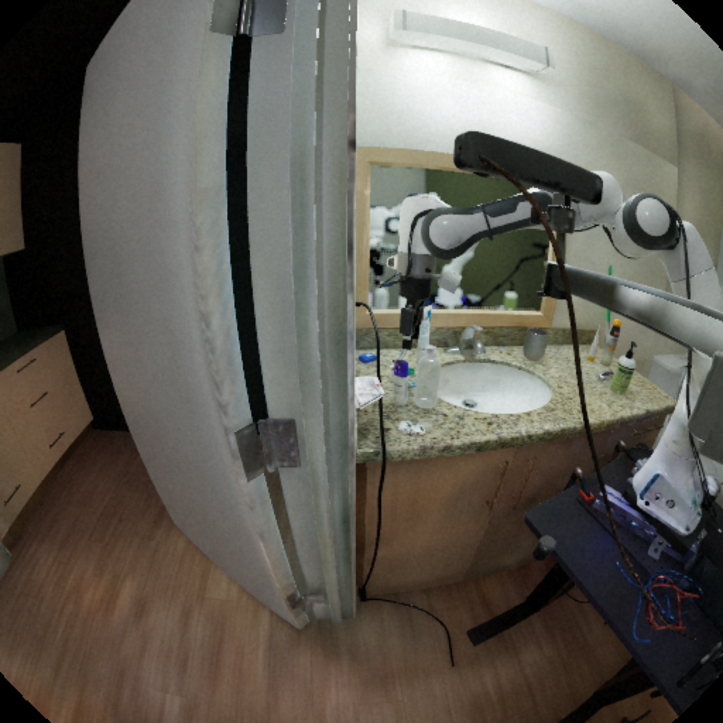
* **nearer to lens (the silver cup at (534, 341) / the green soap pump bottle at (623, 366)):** green soap pump bottle
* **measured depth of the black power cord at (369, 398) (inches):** 28.2
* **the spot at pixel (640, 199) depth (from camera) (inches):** 14.3
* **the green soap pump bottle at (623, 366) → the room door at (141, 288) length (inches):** 52.2
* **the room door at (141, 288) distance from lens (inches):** 21.2
